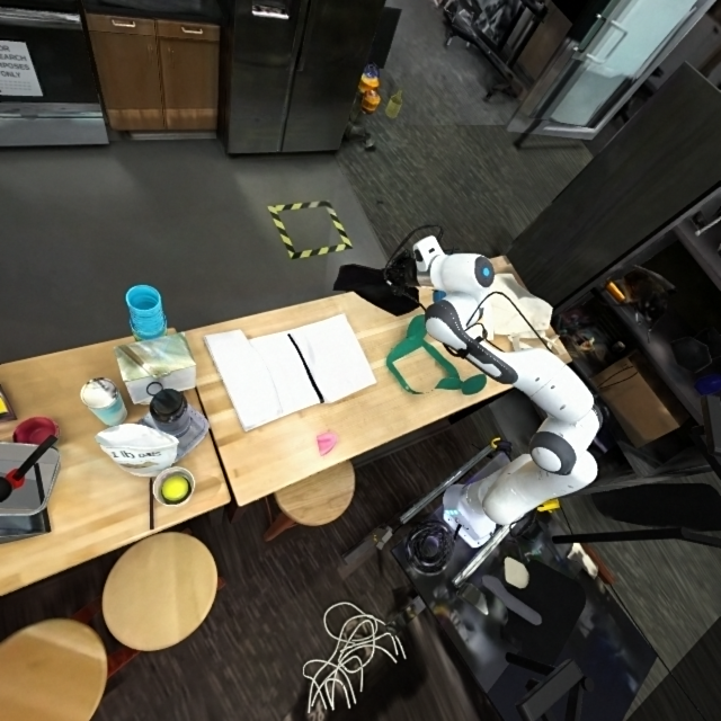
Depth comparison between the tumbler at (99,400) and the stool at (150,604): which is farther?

the stool

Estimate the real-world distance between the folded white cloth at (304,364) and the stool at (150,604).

~2.9 feet

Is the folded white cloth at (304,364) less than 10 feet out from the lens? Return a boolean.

true

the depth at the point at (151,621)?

~4.2 feet

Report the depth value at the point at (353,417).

~4.7 feet

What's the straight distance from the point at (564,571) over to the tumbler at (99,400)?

~5.4 feet

